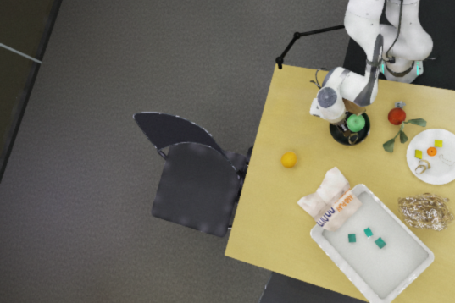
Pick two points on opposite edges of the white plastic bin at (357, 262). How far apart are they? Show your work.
Actual size ≈ 35.2 cm
Edges: (345, 221), (409, 285)
Size in the image = √((409 − 345)² + (285 − 221)²) = 91 px
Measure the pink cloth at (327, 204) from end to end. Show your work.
Actual size ≈ 20.9 cm
Edges: (313, 219), (349, 183)
Size in the image = √((349 − 313)² + (219 − 183)²) = 51 px
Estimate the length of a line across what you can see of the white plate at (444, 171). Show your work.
Actual size ≈ 22.6 cm
Edges: (436, 128), (436, 184)
Size in the image = 184 − 128 = 56 px
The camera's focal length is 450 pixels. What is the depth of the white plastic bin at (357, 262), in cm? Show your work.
Depth = focal length × actual size ÷ size in the image = 450 × 35.2 ÷ 91 = 174.1 cm
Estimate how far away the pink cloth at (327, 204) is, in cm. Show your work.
Depth = focal length × actual size ÷ size in the image = 450 × 20.9 ÷ 51 = 184.4 cm
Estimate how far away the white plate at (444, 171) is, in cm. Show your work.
Depth = focal length × actual size ÷ size in the image = 450 × 22.6 ÷ 56 = 181.6 cm
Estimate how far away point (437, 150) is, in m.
1.801
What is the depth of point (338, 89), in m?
1.520
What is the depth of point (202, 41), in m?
3.448
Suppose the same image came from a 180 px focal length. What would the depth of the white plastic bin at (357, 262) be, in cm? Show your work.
Depth = focal length × actual size ÷ size in the image = 180 × 35.2 ÷ 91 = 69.6 cm
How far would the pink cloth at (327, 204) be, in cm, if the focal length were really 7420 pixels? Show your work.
Depth = focal length × actual size ÷ size in the image = 7420 × 20.9 ÷ 51 = 3040.7 cm
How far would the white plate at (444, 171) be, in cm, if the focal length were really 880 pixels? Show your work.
Depth = focal length × actual size ÷ size in the image = 880 × 22.6 ÷ 56 = 355.1 cm
